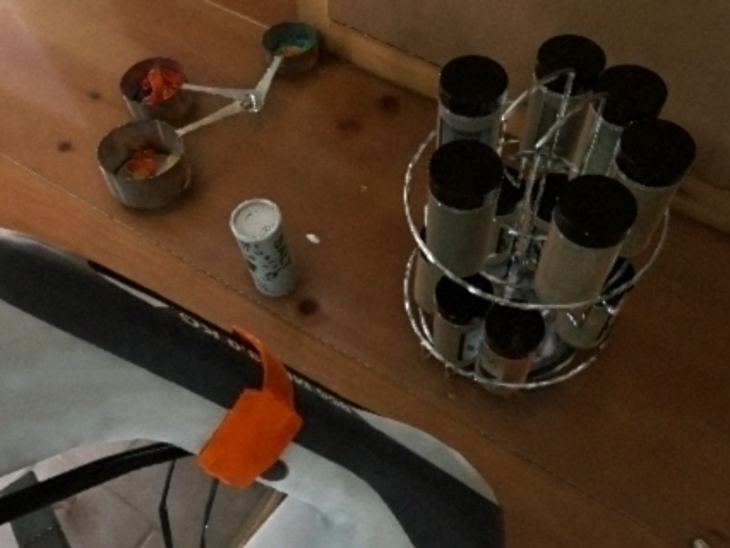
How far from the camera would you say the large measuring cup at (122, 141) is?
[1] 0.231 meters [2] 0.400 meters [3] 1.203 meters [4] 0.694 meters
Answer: [4]
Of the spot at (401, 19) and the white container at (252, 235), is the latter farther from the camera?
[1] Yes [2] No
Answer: [2]
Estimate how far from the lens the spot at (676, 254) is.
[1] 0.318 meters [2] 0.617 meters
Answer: [2]
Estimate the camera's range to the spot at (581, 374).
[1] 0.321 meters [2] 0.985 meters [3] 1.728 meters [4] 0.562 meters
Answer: [4]
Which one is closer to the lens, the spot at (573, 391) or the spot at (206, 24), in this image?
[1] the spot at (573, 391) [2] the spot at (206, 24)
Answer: [1]
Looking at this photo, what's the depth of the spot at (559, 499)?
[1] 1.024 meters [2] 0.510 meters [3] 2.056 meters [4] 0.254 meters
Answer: [2]
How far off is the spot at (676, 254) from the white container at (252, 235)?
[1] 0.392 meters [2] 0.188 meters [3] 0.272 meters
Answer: [1]
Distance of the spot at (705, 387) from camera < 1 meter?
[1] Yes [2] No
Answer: [1]
